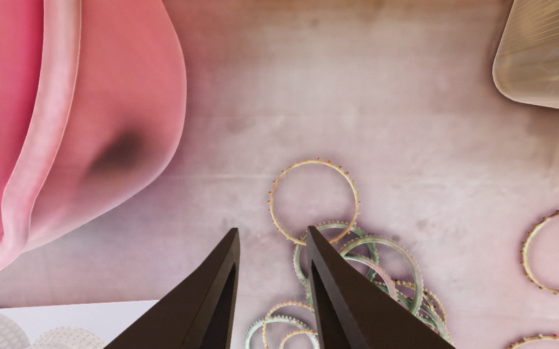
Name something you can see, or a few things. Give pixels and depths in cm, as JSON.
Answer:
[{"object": "green bangle", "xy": [441, 324], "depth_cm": 13.7}, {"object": "pink container", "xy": [97, 88], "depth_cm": 5.2}]

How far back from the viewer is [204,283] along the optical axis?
0.07 metres

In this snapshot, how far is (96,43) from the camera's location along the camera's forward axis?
0.161 ft

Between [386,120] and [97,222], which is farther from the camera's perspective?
[97,222]

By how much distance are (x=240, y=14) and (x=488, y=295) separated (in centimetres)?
23.3

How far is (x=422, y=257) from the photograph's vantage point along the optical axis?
0.15 meters

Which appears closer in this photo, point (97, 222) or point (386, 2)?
point (386, 2)

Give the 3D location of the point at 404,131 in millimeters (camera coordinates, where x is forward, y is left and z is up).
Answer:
(135, -74, 25)

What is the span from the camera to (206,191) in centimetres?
15.4

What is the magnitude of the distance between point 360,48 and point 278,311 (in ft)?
0.59

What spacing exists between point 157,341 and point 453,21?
0.18 m

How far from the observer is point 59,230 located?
0.253ft

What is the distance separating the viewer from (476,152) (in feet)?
0.44

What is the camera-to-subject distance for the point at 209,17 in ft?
0.44

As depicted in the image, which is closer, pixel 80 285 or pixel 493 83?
pixel 493 83

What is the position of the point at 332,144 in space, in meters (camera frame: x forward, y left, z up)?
(0.141, -0.032, 0.019)

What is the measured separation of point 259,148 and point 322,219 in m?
0.06

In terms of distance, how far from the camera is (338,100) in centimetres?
13.6
